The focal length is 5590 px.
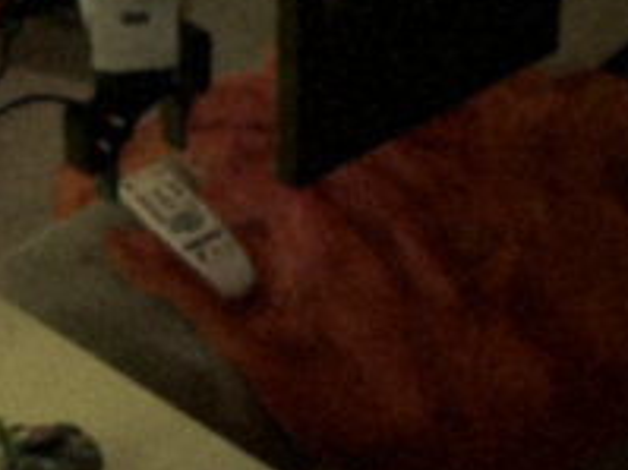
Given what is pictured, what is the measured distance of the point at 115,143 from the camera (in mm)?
4237

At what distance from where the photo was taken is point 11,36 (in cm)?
419.4

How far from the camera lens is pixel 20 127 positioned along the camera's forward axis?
16.487 feet

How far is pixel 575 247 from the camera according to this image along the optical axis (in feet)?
14.809

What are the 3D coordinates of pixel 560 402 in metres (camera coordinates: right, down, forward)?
(0.198, 0.134, 4.496)

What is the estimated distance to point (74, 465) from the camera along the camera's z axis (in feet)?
13.328

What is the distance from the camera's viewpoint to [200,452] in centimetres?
412.5

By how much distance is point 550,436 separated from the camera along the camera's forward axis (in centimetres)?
449.9

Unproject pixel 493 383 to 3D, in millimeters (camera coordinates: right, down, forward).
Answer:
(143, 118, 4436)

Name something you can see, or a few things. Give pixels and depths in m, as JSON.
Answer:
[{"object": "toy car", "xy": [20, 455], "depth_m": 4.064}, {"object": "light grey remote control", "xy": [162, 203], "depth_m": 4.430}]

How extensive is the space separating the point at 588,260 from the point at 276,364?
0.314m

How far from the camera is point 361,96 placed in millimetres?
3649
